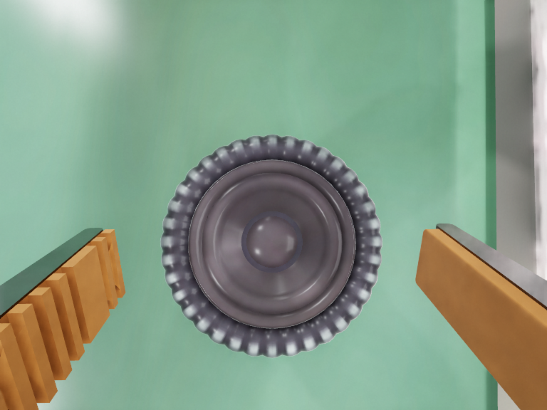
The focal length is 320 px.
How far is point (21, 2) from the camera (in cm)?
18.3
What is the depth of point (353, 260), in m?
0.083
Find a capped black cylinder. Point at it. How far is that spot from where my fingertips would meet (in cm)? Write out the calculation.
Where the fingertips would meet: at (272, 257), depth ~ 7.3 cm
Capped black cylinder: at (271, 259), depth ~ 8.8 cm
Forward = object depth - fingertip depth = 8.8 - 7.3 = 1.5 cm
Right of the fingertips ~ 0.0 cm
Down from the fingertips ~ 0.3 cm
Distance = sqrt(forward**2 + right**2 + down**2) = sqrt(1.5**2 + 0.0**2 + 0.3**2) = 1.5 cm
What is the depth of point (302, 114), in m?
0.180
